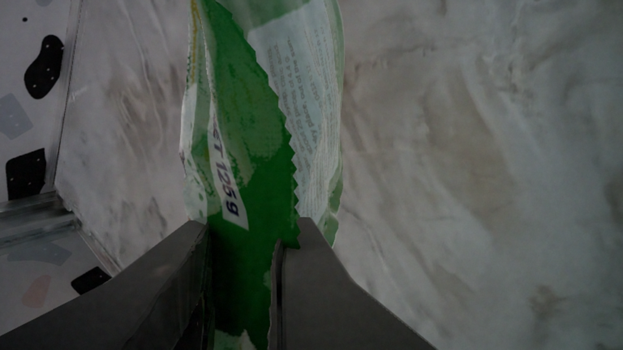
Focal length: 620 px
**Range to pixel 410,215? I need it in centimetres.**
25.2cm

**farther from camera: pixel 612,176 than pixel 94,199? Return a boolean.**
false

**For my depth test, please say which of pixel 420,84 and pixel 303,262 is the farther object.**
pixel 420,84

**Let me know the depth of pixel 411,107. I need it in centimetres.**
24.1cm

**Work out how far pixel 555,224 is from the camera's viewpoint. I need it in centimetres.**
21.2cm

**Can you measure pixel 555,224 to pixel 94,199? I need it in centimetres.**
31.3cm

